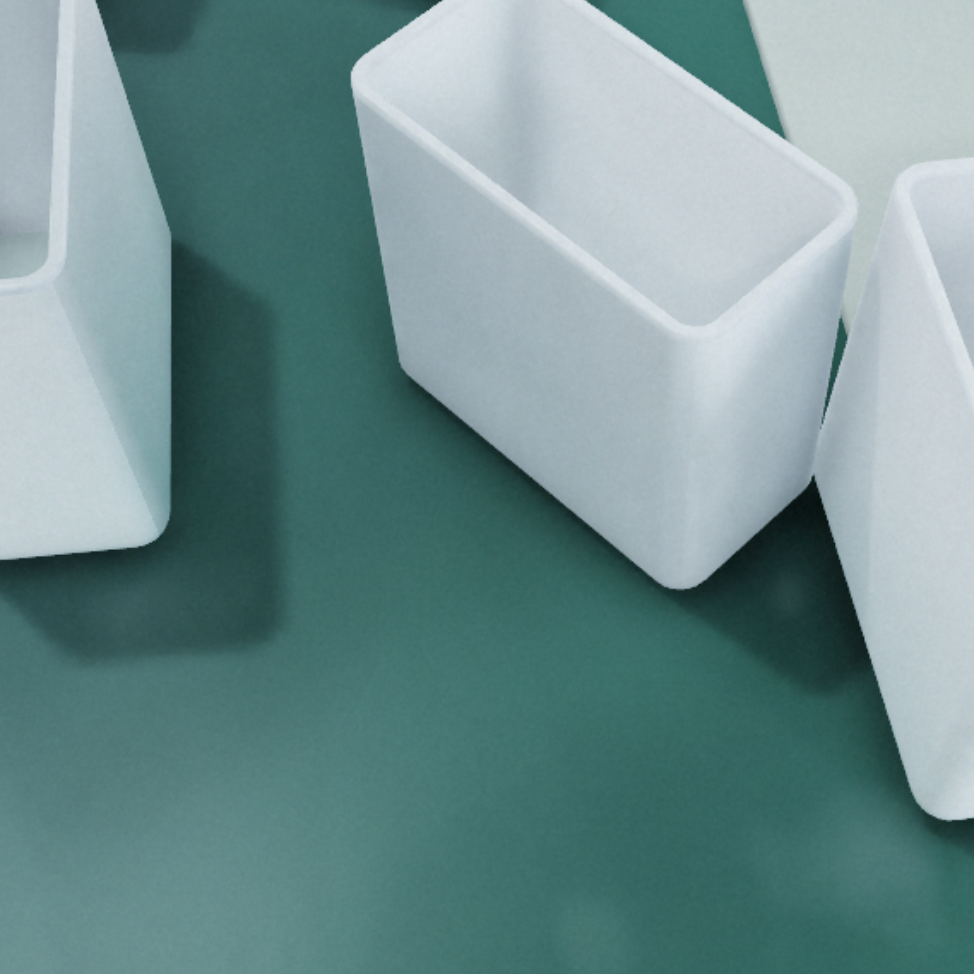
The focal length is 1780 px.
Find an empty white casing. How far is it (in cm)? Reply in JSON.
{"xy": [642, 339], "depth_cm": 20.0}
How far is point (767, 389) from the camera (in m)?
0.215
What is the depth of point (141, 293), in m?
0.242
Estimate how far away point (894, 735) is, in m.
0.229
